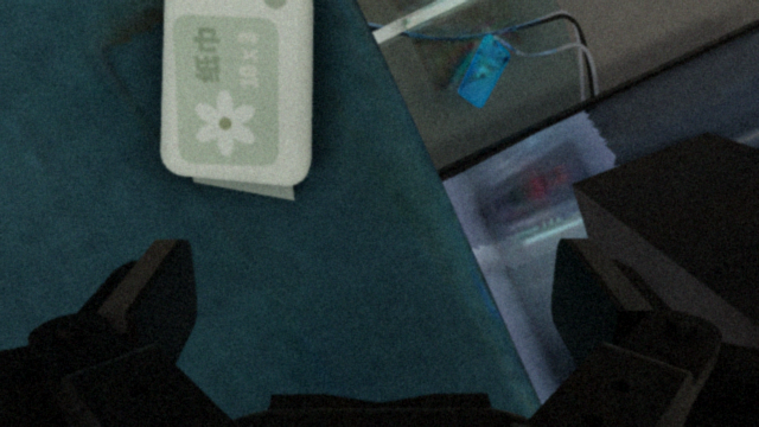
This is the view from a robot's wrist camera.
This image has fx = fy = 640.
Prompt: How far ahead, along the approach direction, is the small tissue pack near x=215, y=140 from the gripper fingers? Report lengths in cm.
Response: roughly 9.8 centimeters

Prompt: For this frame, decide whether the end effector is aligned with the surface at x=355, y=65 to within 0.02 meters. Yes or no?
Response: no

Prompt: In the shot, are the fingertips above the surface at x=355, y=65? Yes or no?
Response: no

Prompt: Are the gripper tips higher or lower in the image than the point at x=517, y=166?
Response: lower

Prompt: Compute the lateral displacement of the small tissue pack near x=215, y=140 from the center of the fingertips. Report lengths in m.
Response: left: 0.060 meters

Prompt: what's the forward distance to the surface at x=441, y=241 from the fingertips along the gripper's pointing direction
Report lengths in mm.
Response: roughly 119 millimeters

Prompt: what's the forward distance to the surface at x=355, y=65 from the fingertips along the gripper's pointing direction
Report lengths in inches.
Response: roughly 4.8 inches

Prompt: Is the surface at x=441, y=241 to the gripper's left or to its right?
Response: right

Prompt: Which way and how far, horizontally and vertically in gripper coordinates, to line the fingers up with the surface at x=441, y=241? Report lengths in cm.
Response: right: 3.1 centimeters, then down: 4.4 centimeters

